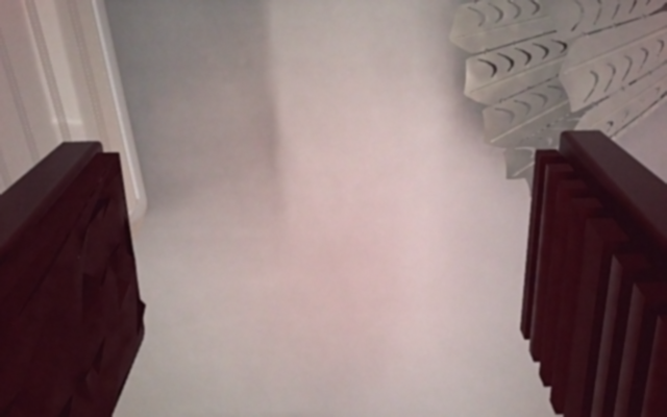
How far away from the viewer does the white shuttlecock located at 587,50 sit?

13.2 cm

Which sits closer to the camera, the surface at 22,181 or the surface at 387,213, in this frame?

the surface at 22,181

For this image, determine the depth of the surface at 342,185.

21.5 cm

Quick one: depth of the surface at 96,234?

6.6 cm

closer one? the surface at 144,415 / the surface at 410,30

the surface at 410,30

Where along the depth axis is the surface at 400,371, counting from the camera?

25.4 cm

